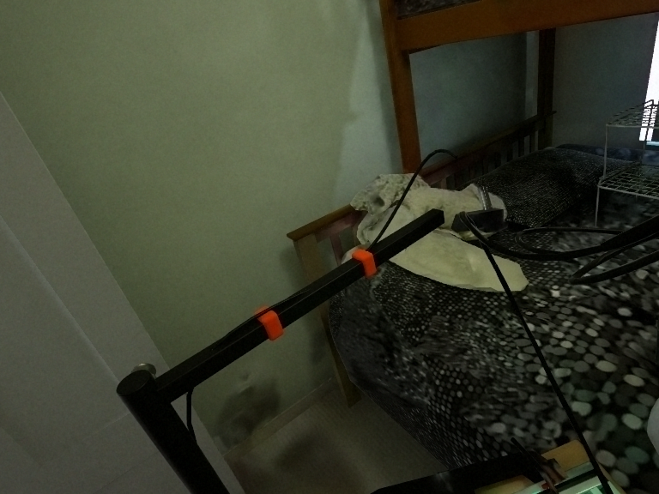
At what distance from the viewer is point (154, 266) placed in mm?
1291

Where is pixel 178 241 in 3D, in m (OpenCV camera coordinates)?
(-0.495, -0.018, 1.308)

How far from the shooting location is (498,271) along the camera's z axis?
0.480m

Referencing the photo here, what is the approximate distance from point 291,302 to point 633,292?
0.939 metres

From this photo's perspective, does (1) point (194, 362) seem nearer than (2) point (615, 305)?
Yes

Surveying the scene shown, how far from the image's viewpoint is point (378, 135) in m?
1.614

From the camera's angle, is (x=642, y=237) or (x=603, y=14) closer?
(x=642, y=237)

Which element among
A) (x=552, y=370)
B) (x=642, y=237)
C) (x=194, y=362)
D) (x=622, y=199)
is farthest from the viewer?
(x=622, y=199)

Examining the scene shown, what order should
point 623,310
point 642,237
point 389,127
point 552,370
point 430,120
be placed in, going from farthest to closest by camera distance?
point 430,120, point 389,127, point 623,310, point 552,370, point 642,237

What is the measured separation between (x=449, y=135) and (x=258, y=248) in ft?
3.536

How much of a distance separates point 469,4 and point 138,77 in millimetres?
957

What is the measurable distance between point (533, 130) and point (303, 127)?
1.298m

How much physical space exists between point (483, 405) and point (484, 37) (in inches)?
39.09

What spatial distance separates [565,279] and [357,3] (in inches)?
46.54

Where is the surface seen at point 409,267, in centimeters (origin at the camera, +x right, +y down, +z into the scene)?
(26.2, 6.6, 122.8)

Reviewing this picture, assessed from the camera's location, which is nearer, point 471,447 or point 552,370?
point 552,370

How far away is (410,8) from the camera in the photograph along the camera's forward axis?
4.069 ft

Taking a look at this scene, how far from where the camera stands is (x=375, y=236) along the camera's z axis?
142.0cm

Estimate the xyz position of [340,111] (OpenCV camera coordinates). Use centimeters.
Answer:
(4.5, -52.2, 148.6)

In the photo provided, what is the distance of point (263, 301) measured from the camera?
155.0cm

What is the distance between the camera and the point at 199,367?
434 mm

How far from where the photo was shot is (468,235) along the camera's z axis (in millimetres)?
1254

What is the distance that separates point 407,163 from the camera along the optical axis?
1.541 metres
